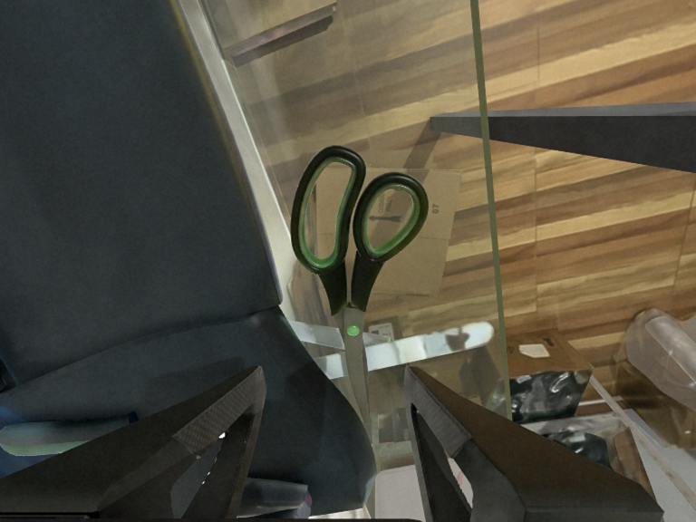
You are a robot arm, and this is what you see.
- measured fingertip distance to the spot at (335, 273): 71 millimetres
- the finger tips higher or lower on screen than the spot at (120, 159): Lower
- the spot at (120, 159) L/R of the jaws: Left
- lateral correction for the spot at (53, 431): Left
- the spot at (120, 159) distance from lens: 151 millimetres
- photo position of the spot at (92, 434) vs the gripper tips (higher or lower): Lower
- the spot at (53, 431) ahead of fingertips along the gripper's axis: 63 millimetres
